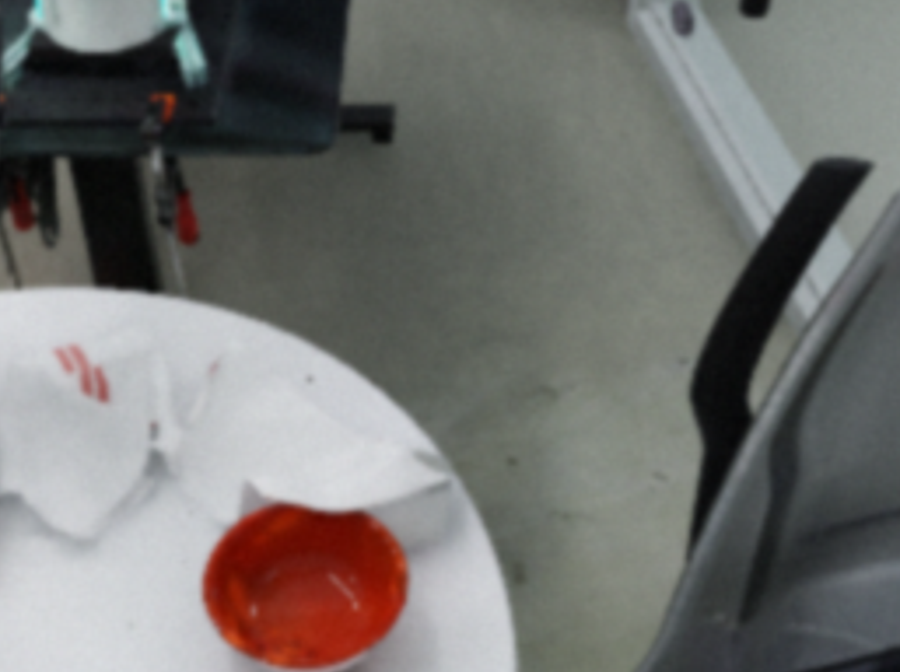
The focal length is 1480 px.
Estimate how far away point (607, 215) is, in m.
2.772
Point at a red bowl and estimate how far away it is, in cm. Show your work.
Pixel: (285, 558)
Endpoints: (203, 581), (405, 602)
Span in the image = √((405 − 203)² + (602 − 581)²) = 203 px
Physical span ≈ 16.4 cm
Depth = focal length × physical span ÷ span in the image = 1480 × 16.4 ÷ 203 = 119.6 cm
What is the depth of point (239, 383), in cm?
141.1
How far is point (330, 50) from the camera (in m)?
1.783
